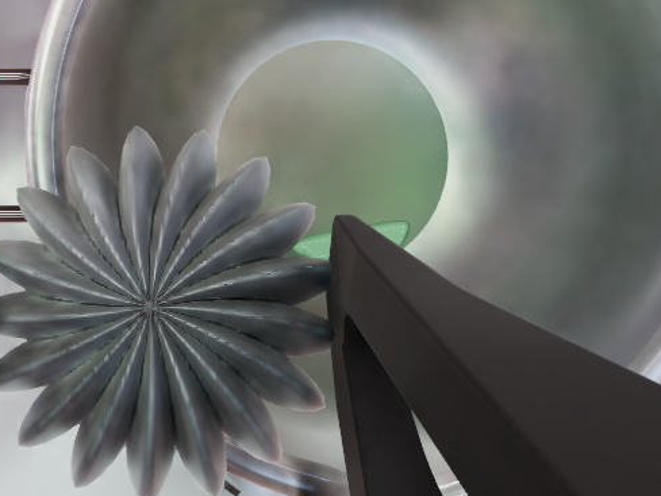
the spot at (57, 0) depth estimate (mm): 153
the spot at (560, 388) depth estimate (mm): 67
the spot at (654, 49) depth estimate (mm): 195
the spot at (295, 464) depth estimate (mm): 168
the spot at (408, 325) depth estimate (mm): 83
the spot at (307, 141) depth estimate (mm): 232
